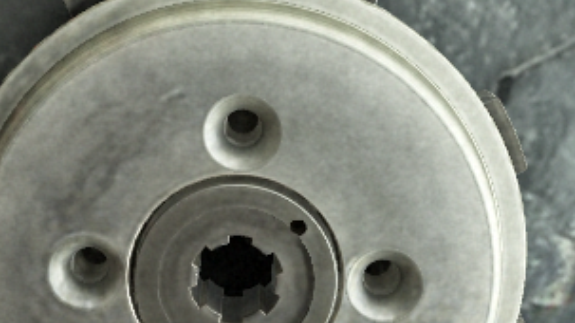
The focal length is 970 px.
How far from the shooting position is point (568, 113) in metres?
0.204

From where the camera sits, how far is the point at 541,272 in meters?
0.212

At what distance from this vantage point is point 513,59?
20.1 centimetres

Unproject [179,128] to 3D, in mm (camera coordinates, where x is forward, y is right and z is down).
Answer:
(170, -19, -6)

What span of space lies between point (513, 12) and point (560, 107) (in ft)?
0.074

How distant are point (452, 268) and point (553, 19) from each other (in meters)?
0.058

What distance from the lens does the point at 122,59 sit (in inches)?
6.58

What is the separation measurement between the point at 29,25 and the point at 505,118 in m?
0.097

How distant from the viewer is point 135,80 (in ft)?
0.551

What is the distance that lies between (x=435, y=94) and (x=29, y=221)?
0.251 ft

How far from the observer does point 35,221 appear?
0.173 m

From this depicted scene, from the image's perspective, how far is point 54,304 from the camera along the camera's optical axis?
0.177 meters

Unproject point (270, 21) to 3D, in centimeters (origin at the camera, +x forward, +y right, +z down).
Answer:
(16.6, -0.3, -2.4)

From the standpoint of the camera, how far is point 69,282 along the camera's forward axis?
0.179m

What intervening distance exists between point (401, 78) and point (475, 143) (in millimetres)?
21

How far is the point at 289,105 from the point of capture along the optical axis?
170mm

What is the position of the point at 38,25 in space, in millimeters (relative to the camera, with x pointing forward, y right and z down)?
(195, -51, -28)
